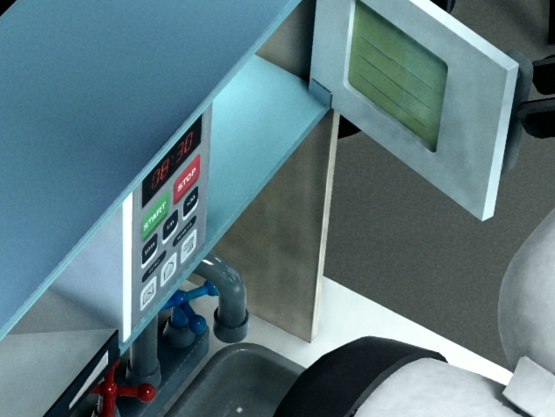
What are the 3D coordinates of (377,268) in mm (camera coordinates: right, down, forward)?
(113, 68, 2815)

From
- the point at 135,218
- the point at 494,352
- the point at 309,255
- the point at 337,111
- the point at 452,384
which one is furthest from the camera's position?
the point at 494,352

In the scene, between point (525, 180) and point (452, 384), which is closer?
point (452, 384)

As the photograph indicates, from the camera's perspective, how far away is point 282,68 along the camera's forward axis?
1.55 meters

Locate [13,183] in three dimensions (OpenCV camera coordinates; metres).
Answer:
(-0.138, -0.013, 1.296)

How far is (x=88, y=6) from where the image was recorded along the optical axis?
138.3 centimetres

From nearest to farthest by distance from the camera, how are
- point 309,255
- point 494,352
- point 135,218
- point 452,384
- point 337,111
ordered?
1. point 452,384
2. point 135,218
3. point 337,111
4. point 309,255
5. point 494,352

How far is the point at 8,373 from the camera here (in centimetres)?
132.1

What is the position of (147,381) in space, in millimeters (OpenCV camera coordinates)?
(-87, 116, 1668)

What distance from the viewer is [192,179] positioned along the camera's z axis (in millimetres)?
1390

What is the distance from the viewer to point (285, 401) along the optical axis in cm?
102.0

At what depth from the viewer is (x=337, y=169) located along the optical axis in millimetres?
2908

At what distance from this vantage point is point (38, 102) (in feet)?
4.38

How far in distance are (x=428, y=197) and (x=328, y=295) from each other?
1.13 m

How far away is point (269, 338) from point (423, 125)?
1.027 ft

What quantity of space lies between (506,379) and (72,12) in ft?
1.63

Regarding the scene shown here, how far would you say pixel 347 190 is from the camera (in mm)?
2888

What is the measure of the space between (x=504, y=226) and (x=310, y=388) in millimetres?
1871

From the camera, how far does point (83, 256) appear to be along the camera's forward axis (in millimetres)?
1368

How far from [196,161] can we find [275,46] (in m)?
0.18

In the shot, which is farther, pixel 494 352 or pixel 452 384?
pixel 494 352

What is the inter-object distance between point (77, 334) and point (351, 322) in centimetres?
42.0

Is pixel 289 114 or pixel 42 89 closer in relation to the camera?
pixel 42 89
